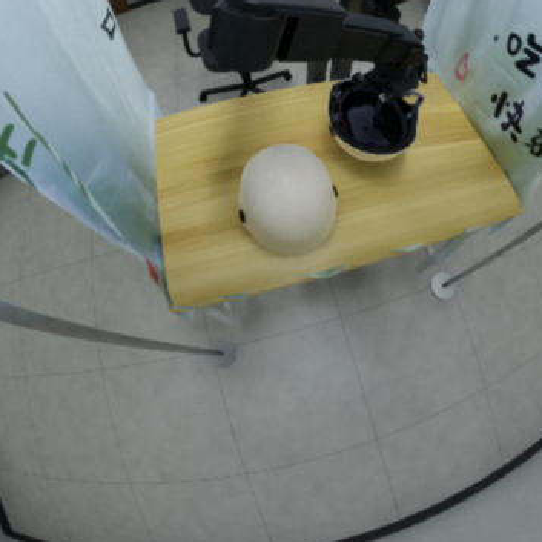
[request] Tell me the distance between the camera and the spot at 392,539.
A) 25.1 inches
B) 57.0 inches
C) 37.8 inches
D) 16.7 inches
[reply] C
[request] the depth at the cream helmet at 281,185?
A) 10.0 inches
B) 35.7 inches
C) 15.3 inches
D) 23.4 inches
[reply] D
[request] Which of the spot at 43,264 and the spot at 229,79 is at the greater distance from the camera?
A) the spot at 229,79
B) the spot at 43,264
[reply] A
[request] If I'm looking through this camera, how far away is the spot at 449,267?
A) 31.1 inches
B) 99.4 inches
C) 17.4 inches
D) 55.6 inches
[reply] D
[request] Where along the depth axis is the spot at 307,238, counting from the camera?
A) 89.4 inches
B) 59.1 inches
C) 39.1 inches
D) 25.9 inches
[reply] D
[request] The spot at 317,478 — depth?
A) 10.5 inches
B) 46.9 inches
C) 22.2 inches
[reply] B
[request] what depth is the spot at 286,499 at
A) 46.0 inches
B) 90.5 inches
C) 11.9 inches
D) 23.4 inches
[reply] A
